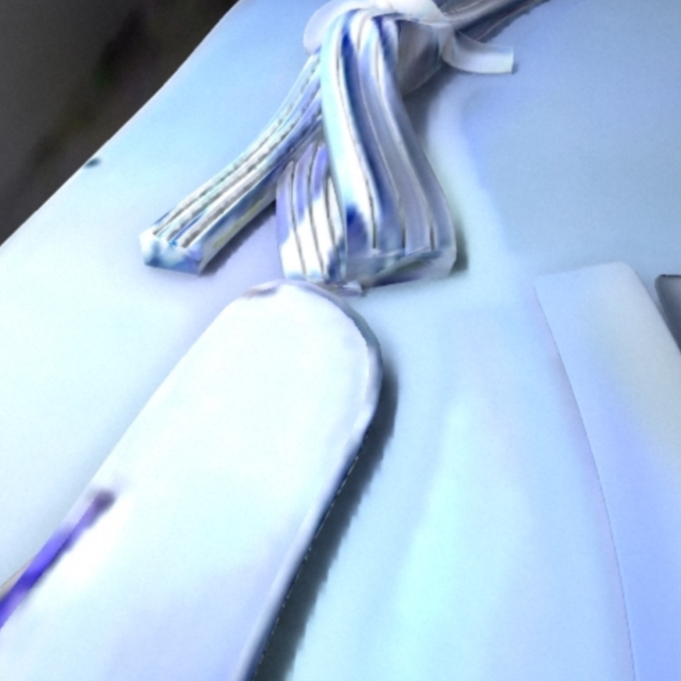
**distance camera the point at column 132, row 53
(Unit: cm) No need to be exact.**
104

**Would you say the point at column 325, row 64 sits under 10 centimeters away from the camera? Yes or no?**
No

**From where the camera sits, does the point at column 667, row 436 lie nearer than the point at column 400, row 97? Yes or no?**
Yes

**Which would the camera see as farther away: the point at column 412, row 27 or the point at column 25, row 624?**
point at column 412, row 27

